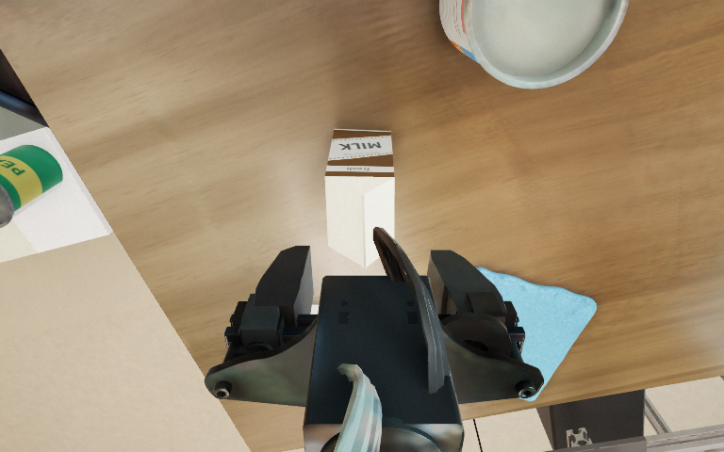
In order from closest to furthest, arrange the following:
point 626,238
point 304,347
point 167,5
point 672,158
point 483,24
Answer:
point 304,347
point 483,24
point 167,5
point 672,158
point 626,238

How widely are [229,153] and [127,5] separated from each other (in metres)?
0.100

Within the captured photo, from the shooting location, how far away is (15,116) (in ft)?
1.848

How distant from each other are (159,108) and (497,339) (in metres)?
0.251

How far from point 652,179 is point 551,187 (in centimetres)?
6.8

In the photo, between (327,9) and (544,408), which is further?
(544,408)

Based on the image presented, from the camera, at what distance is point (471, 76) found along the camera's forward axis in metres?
0.270

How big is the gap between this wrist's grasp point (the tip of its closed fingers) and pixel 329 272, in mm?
153

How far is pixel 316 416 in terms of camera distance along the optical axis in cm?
7.9

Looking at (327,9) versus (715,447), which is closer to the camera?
(327,9)

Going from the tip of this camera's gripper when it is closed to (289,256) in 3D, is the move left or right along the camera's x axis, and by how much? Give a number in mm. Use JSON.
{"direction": "left", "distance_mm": 31}

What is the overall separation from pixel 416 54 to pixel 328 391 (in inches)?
9.01

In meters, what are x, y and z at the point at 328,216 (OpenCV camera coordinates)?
(-0.017, -0.005, 0.227)

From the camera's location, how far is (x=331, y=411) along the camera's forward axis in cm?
8.0

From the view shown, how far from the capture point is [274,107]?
28.0cm

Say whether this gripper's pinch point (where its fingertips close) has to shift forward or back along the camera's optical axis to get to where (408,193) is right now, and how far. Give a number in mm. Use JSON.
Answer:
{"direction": "forward", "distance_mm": 118}

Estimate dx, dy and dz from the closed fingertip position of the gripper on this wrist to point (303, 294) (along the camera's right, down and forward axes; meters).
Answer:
(-0.025, 0.008, -0.028)

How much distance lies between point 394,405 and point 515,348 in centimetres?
7.6

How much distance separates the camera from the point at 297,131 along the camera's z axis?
0.942 feet

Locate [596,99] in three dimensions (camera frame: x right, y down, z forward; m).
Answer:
(0.147, -0.079, 0.276)

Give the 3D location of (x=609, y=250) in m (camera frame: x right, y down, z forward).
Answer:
(0.184, 0.019, 0.327)

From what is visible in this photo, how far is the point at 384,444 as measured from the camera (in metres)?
0.078

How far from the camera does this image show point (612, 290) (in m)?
0.344

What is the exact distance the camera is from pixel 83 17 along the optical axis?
25.7 centimetres

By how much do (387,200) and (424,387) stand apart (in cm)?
14.1

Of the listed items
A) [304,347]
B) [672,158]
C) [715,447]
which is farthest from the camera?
[715,447]
